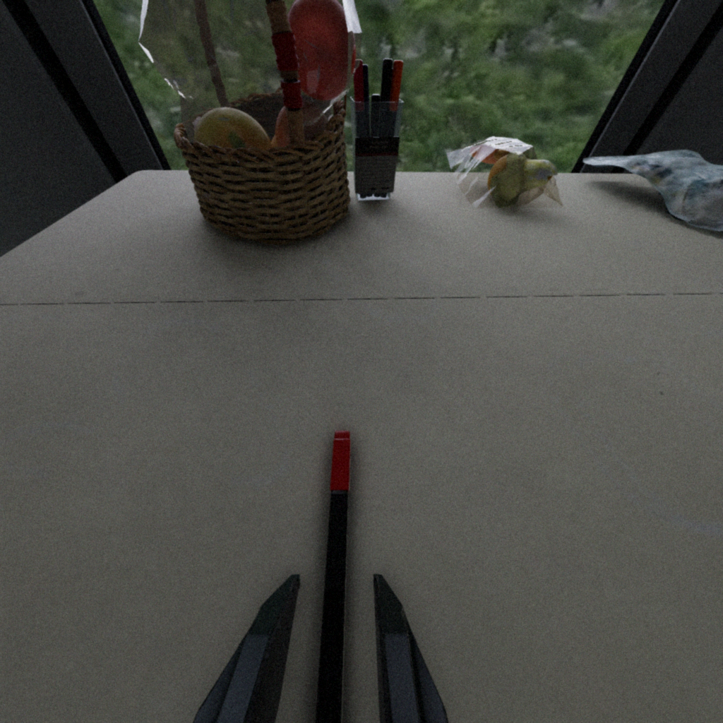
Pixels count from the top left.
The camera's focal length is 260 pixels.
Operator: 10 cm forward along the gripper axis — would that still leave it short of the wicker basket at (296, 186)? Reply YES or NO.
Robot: YES
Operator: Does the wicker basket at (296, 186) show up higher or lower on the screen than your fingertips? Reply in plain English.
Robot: In the camera image, the wicker basket at (296, 186) appears higher than the fingertips.
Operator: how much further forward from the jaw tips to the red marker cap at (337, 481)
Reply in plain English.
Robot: I'd say 4.0 cm.
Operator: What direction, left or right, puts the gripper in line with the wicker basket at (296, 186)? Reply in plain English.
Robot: That's left.
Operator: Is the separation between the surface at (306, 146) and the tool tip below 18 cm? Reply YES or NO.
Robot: NO
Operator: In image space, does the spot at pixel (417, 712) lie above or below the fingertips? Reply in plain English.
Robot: The spot at pixel (417, 712) appears below the fingertips in the picture.
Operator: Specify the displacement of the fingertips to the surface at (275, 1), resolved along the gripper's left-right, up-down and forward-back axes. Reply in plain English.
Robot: Approximately 5.7 cm left, 34.7 cm up and 15.7 cm forward.
